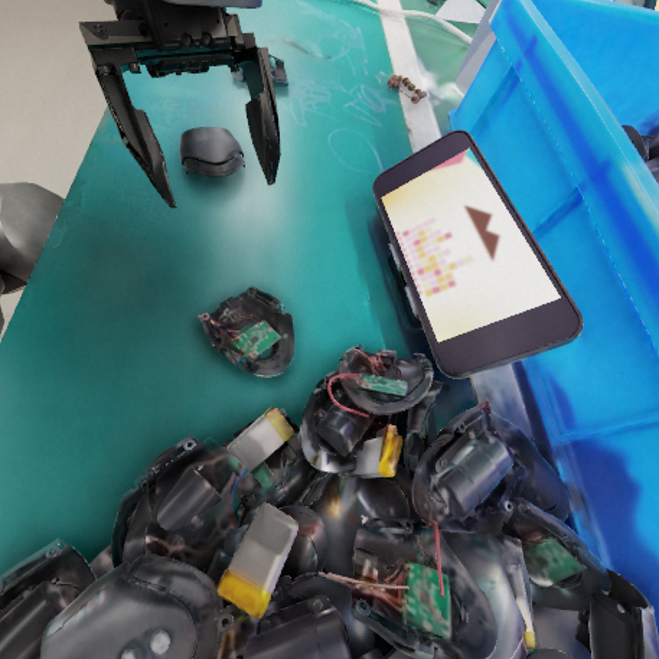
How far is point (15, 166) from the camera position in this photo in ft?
3.610

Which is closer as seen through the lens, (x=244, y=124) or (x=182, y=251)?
(x=182, y=251)

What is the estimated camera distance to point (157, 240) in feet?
0.808

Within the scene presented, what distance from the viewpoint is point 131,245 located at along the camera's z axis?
240 millimetres

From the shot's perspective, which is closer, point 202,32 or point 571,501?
point 202,32

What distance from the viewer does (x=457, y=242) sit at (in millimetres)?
234

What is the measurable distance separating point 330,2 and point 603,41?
0.360m

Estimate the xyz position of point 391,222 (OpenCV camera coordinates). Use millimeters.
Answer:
(47, -84, 263)

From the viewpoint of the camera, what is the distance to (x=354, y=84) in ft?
1.272

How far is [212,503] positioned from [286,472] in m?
0.040

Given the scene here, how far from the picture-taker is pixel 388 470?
0.164 meters

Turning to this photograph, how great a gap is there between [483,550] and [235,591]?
11.6 cm

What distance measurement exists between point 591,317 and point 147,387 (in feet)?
0.905

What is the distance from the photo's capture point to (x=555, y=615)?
7.75 inches

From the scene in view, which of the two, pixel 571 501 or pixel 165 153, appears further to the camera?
pixel 165 153

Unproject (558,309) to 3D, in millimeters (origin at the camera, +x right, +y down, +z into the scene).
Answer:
(128, -12, 198)

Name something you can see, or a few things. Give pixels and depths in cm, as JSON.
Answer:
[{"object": "open plastic casing", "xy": [411, 591], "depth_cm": 15.4}, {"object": "black phone", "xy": [441, 228], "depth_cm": 24.2}]

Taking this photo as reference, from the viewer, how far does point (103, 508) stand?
17.4 centimetres
